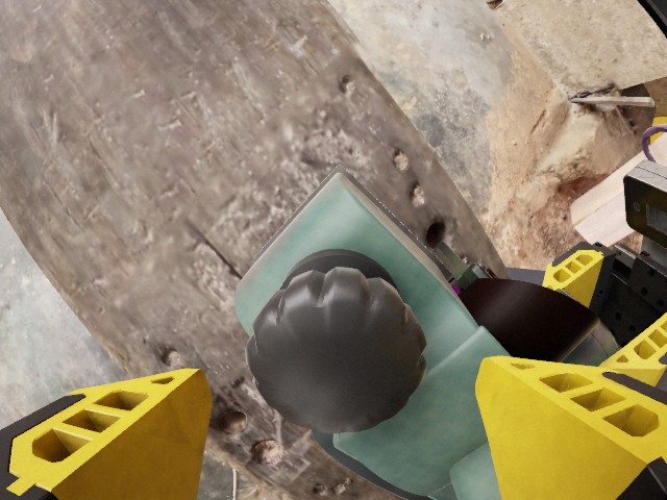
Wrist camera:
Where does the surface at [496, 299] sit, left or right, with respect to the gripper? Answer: right
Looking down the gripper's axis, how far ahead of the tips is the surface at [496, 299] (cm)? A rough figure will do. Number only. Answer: 4
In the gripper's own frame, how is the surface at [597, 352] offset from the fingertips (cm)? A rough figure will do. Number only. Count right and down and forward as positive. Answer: (13, 3, 3)
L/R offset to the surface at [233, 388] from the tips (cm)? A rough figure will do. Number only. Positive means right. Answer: -7
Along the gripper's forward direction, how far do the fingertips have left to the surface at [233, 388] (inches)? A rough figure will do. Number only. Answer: 3
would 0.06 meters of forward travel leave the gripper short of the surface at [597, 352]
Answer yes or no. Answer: no
